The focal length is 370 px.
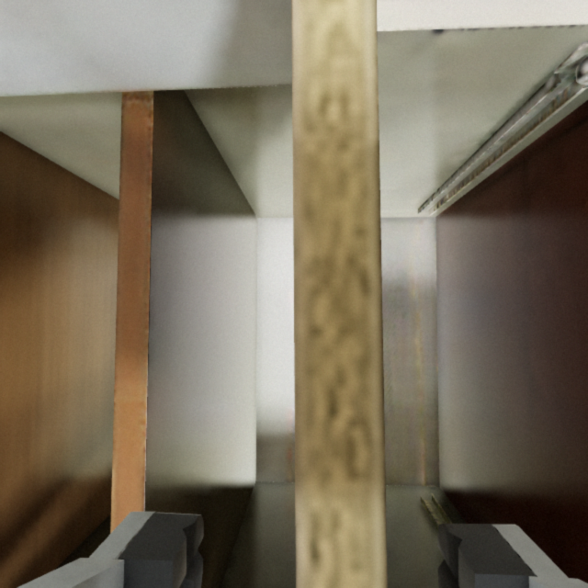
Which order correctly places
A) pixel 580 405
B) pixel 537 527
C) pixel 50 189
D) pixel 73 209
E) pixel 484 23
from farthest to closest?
pixel 73 209
pixel 50 189
pixel 537 527
pixel 580 405
pixel 484 23

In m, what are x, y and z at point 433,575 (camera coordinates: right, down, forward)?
(0.118, 0.239, 0.312)

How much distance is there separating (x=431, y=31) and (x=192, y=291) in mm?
182

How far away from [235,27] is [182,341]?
15.1 cm

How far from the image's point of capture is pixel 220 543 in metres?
0.294

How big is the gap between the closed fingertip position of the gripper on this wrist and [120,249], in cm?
14.4

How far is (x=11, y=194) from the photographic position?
0.888 ft

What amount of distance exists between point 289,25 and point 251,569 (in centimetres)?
38.5

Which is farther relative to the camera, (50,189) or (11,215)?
(50,189)

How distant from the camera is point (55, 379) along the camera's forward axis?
12.48 inches

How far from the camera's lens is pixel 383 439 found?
0.065 m

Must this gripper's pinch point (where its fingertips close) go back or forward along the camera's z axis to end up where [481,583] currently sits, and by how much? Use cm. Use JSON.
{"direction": "back", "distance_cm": 2.0}

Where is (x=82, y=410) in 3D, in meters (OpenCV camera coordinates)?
(-0.204, 0.112, 0.354)

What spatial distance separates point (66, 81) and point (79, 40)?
3.0 centimetres

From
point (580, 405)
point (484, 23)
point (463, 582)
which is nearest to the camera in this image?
point (463, 582)

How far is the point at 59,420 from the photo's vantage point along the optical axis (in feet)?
1.055

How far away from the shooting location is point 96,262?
37.8 cm

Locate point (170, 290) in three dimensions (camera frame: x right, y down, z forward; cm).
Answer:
(-6.4, -0.2, 19.1)

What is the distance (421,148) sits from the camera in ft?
0.936

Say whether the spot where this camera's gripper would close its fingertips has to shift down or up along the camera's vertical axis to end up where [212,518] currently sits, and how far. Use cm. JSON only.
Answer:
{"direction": "down", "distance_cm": 11.2}

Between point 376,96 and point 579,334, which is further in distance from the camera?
point 579,334

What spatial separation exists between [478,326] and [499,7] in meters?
0.271

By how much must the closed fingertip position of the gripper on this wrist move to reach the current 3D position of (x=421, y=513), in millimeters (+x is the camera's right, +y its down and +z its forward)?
(137, 190, 331)

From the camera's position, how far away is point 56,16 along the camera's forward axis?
0.125 m

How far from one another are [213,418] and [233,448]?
89 millimetres

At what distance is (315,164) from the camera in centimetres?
6.7
